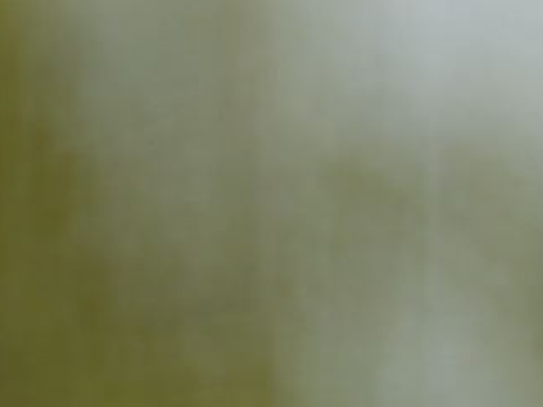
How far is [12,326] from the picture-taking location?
0.169 meters

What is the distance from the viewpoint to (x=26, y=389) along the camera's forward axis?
0.552ft

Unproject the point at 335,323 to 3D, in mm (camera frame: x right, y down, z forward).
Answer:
(9, 17, 154)

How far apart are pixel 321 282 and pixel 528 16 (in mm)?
46

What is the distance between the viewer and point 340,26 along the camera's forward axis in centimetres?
15.3

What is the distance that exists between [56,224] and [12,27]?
0.032 m

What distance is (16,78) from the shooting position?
0.547 ft

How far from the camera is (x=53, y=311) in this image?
166 mm

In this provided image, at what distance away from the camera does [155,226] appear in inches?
6.35

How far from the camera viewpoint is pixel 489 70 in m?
0.148

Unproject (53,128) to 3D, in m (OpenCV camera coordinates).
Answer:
(-0.034, -0.012, 0.165)

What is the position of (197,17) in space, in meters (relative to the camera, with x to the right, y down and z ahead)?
(-0.011, -0.028, 0.158)

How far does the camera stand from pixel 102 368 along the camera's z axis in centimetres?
16.5

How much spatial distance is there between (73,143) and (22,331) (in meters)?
0.032

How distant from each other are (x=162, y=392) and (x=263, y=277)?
0.024 meters

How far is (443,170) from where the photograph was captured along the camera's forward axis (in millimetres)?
150

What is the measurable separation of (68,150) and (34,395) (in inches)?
1.57
